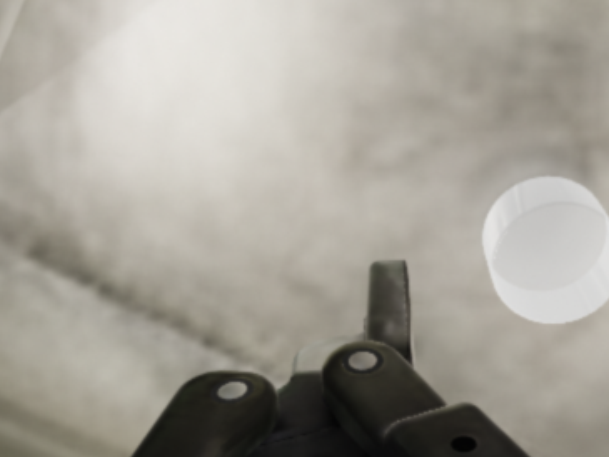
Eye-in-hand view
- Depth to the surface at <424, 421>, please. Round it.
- 10cm
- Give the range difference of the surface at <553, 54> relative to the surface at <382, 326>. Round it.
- 5cm
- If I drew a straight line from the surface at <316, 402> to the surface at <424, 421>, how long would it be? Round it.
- 3cm
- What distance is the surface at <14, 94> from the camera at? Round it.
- 20cm
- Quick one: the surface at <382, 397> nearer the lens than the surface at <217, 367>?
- yes
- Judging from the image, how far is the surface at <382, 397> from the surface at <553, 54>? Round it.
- 10cm
